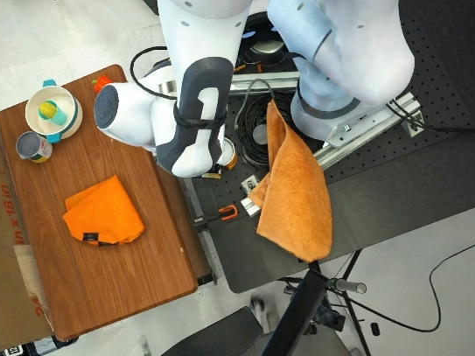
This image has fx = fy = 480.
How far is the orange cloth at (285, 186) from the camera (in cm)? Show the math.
Real span ≈ 32.9 cm
Edges: (267, 108), (303, 260)
Span in the image = sqrt((303 - 267)^2 + (260 - 108)^2) = 156 px
Distance = focal length * real span / span in the image = 480 * 32.9 / 156 = 101.2 cm
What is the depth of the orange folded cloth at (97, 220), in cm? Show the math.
Real span ≈ 16.0 cm
Edges: (71, 233), (132, 203)
Span in the image = sqrt((132 - 71)^2 + (233 - 203)^2) = 68 px
Distance = focal length * real span / span in the image = 480 * 16.0 / 68 = 112.9 cm
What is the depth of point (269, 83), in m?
1.12
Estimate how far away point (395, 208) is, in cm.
108.2
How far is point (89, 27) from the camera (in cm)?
212.2
